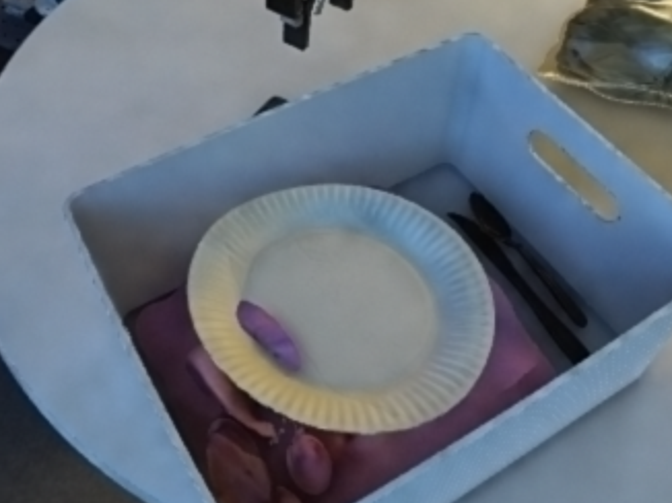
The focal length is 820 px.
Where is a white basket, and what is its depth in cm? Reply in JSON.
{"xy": [452, 106], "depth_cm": 77.1}
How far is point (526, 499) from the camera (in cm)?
60.6
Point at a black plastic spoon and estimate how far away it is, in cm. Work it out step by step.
Pixel: (489, 219)
Opposite edges: (468, 197), (587, 319)
Apparent size = sqrt((587 - 468)^2 + (319 - 197)^2) = 170 px
Real size: about 15.1 cm
Depth = focal length * real size / apparent size = 820 * 15.1 / 170 = 72.8 cm
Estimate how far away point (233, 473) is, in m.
0.53
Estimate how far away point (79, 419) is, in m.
0.64
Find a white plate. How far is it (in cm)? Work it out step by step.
Pixel: (405, 353)
Opposite edges: (190, 308), (494, 308)
Apparent size = 494 - 190 = 304 px
Real size: about 22.0 cm
Depth = focal length * real size / apparent size = 820 * 22.0 / 304 = 59.3 cm
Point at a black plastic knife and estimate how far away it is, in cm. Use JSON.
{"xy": [561, 330], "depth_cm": 69.5}
